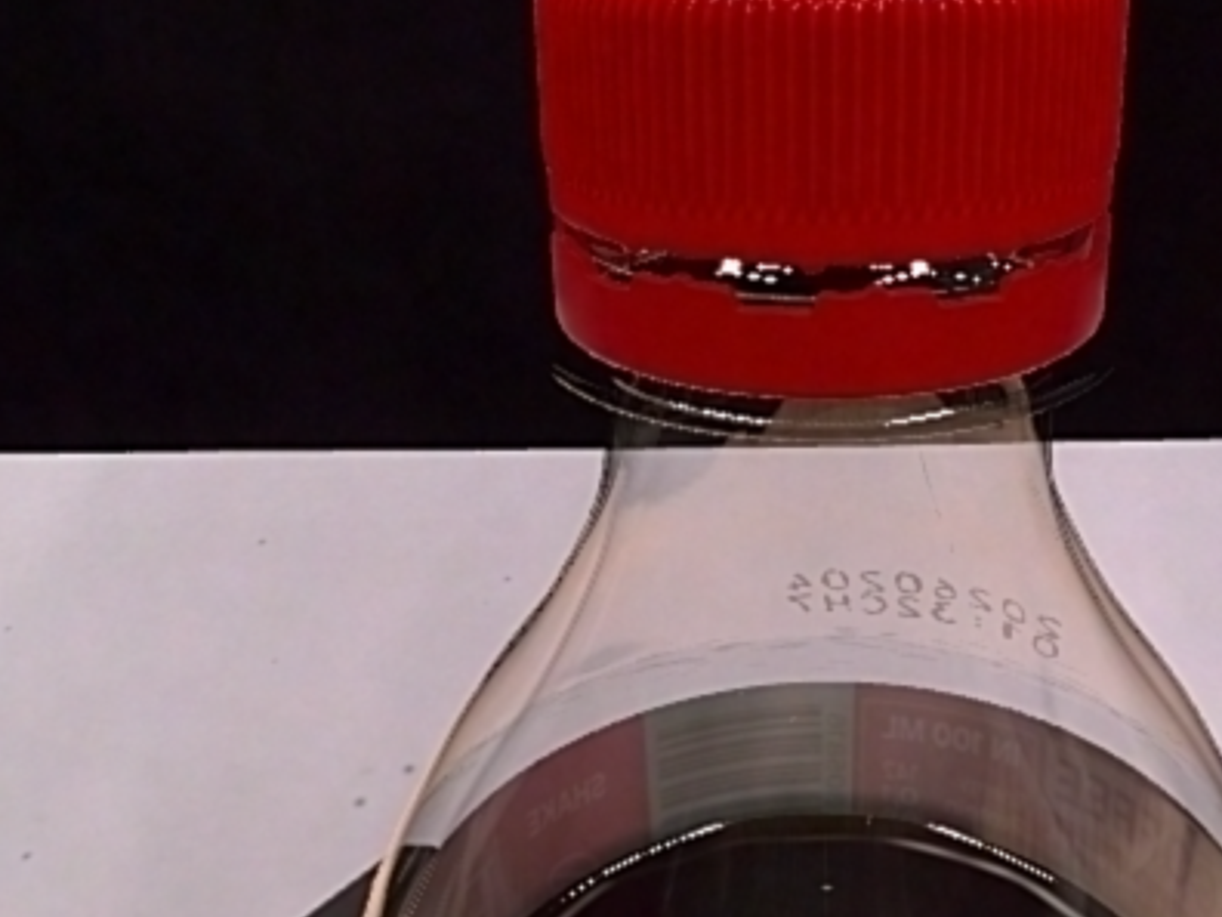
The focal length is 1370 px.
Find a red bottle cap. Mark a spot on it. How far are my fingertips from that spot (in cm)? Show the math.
Where the fingertips would meet: pixel (823, 907), depth ≈ 11.3 cm
Red bottle cap: pixel (769, 152), depth ≈ 5.9 cm
Ahead = object depth - fingertip depth = 5.9 - 11.3 = -5.4 cm
Right of the fingertips ≈ -0.4 cm
Down from the fingertips ≈ -4.8 cm
Distance = √(ahead² + right² + down²) = √((-5.4)² + (-0.4)² + (-4.8)²) = 7.2 cm
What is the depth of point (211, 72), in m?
1.018
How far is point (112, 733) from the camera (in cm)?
25.2
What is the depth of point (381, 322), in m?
1.041
